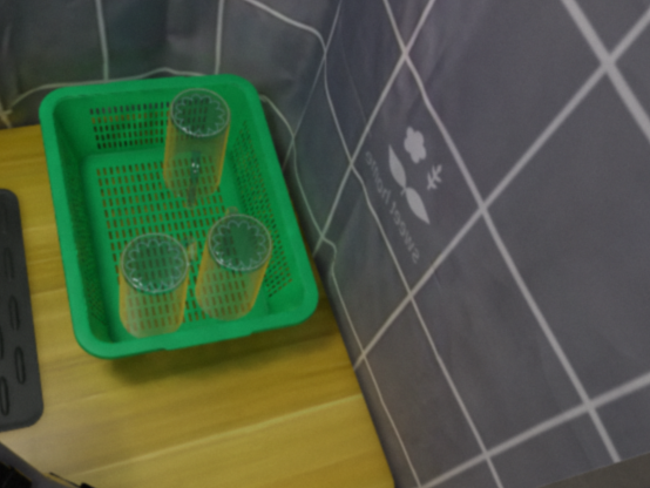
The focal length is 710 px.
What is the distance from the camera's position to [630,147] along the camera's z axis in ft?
1.340

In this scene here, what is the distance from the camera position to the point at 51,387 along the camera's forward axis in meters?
0.774

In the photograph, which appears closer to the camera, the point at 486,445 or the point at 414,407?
the point at 486,445

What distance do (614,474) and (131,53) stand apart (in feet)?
4.802

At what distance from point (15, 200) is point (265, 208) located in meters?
0.309

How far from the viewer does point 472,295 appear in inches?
23.00

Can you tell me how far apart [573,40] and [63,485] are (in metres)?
0.491

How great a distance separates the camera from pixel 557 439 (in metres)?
0.525

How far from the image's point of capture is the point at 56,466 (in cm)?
73.7

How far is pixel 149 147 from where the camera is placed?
0.939m

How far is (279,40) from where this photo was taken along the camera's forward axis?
33.52 inches

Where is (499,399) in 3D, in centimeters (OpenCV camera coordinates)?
(14.2, 12.7, 58.4)

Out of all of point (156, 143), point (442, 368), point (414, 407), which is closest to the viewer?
point (442, 368)

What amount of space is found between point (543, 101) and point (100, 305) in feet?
1.790

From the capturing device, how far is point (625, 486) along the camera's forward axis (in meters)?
1.700

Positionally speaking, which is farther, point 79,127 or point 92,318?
point 79,127

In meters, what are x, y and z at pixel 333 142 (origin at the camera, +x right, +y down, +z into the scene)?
(0.009, -0.110, 0.784)
